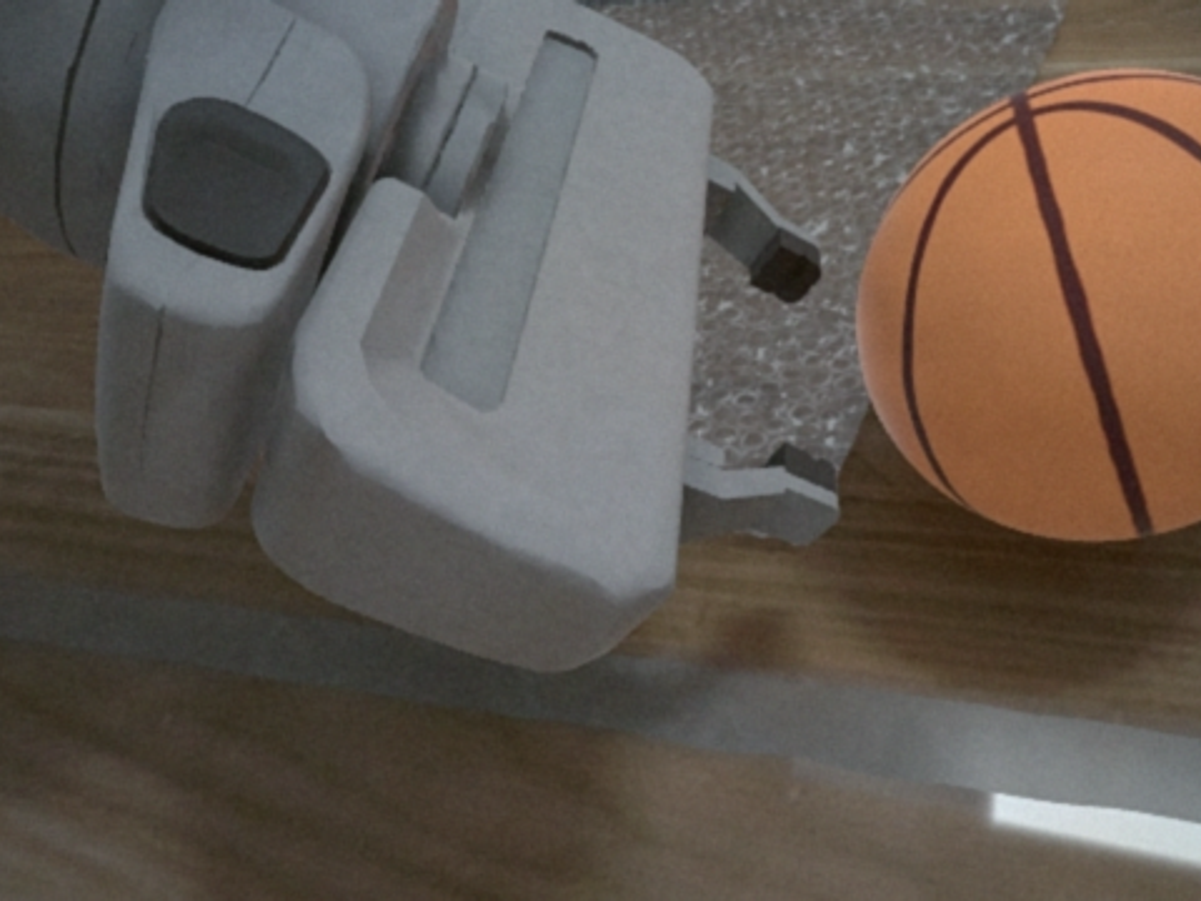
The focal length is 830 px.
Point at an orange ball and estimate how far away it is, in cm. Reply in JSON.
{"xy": [1052, 289], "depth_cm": 16.6}
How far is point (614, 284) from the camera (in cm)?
18.6
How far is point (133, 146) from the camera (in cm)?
12.4
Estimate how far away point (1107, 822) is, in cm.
19.1
